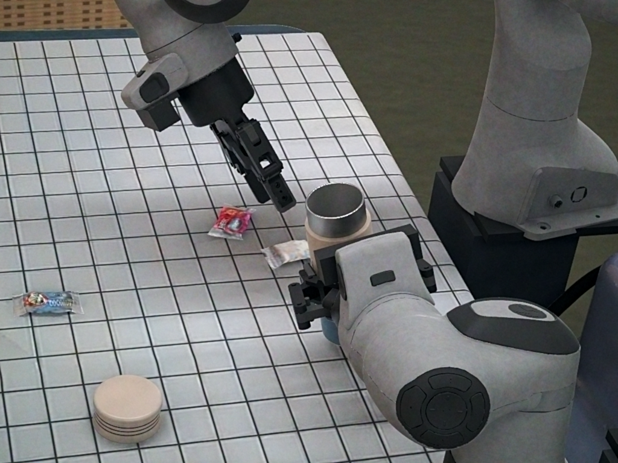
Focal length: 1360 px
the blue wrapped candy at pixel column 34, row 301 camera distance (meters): 1.4
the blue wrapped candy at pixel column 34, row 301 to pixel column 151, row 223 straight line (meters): 0.2
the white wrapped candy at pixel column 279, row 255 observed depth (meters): 1.5
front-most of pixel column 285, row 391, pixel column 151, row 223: pixel column 285, row 391
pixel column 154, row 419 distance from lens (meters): 1.3
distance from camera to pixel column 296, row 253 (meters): 1.5
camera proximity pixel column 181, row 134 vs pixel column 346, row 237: pixel column 346, row 237
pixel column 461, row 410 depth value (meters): 1.0
